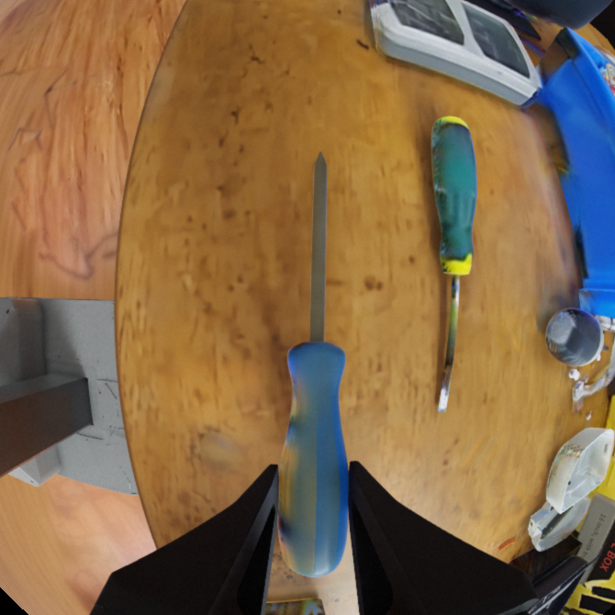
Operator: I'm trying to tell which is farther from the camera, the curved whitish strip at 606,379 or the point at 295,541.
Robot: curved whitish strip at 606,379
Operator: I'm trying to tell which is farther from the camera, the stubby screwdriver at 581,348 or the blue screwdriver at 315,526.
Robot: stubby screwdriver
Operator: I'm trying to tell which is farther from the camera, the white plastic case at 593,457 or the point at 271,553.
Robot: white plastic case at 593,457
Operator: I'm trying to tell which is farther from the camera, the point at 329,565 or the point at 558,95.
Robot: point at 558,95
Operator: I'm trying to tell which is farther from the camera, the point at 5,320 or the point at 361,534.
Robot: point at 5,320
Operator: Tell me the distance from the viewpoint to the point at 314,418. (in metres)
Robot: 0.094
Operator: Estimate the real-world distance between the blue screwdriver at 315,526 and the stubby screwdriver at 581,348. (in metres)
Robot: 0.171
